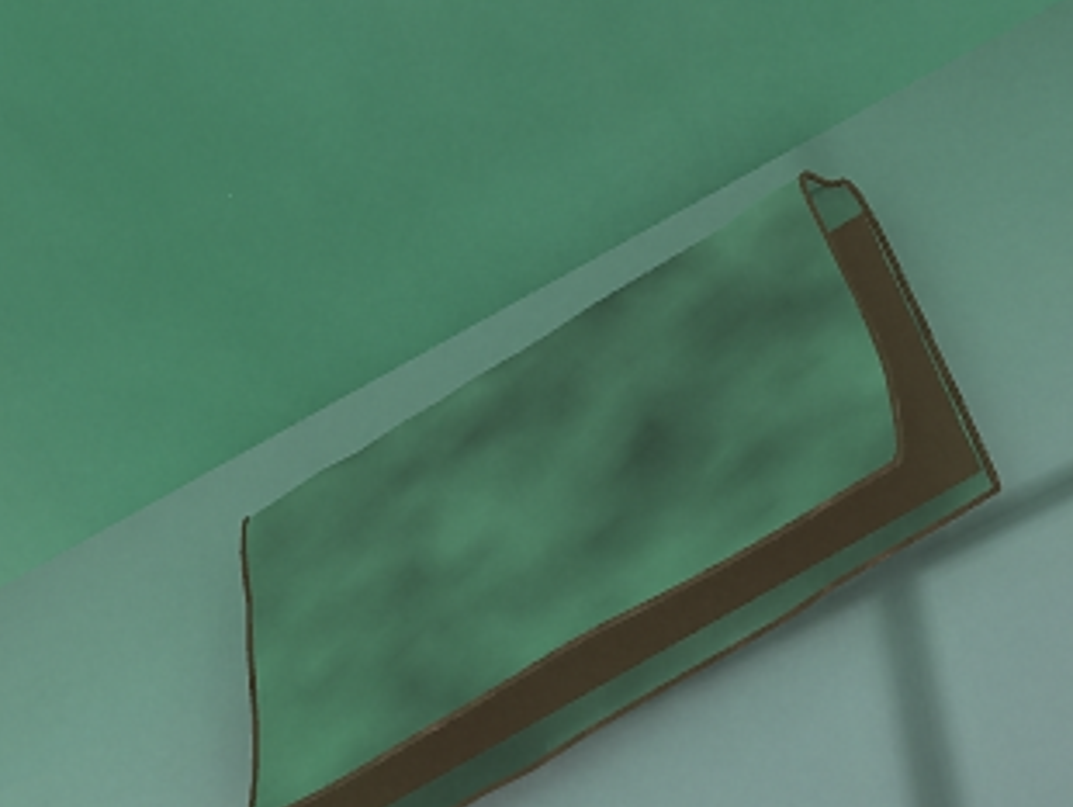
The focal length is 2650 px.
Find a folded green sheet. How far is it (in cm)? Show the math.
Position in the image: (375, 600)
Opposite edges: (252, 724), (923, 318)
Size in the image = √((923 − 252)² + (724 − 318)²) = 784 px
True size ≈ 6.8 cm
Distance = focal length × true size / size in the image = 2650 × 6.8 / 784 = 23.0 cm
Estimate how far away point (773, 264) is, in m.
0.236
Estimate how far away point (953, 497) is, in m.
0.205
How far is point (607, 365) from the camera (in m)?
0.240
